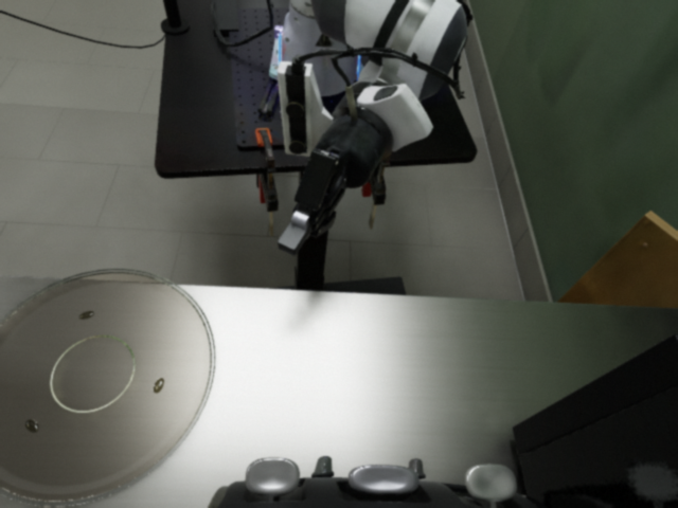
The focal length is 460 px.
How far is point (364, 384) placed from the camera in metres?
0.54

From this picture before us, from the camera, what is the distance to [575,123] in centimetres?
139.2

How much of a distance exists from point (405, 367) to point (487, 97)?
1.84 meters

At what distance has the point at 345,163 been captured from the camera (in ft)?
1.71

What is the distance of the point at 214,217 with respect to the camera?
172.0cm

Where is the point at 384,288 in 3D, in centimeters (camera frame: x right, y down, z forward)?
(14.6, 11.1, 150.0)

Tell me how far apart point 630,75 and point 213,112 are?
3.350 feet

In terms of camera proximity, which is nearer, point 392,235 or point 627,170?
point 627,170

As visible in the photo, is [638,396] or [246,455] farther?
[246,455]

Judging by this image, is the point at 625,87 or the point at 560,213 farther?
the point at 560,213

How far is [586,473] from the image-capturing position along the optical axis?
0.37 m

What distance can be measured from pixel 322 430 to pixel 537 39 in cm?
167.2

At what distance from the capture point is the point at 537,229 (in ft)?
5.22

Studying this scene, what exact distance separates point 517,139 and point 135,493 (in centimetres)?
173.4

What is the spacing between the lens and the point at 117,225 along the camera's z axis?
1664 millimetres

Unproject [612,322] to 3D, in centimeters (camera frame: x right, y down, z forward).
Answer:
(36.0, 9.0, 60.9)

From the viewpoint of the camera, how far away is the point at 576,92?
1.40 metres
